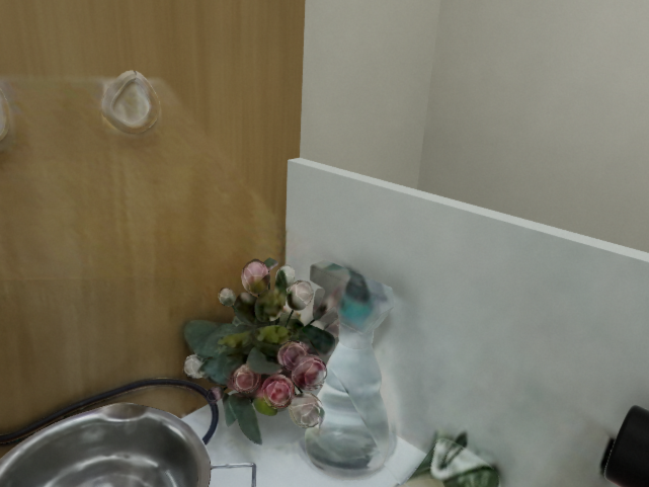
(1) Compute the depth of the artificial flower bouquet @ x=274, y=346 in camera coordinates.
Options: 308.9 cm | 89.2 cm | 47.9 cm | 166.0 cm
Solution: 47.9 cm
(2) Of the point at x=351, y=314 and the point at x=206, y=408, which one is farther from the camera?
Options: the point at x=351, y=314 | the point at x=206, y=408
Solution: the point at x=206, y=408
(3) Are the camera and the spray bottle @ x=358, y=402 separated by more than 20 cm?
Options: Yes | No
Solution: Yes
(4) Estimate depth: the steel melting pot @ x=129, y=452.
Options: 23.3 cm | 36.4 cm | 56.9 cm
Solution: 36.4 cm
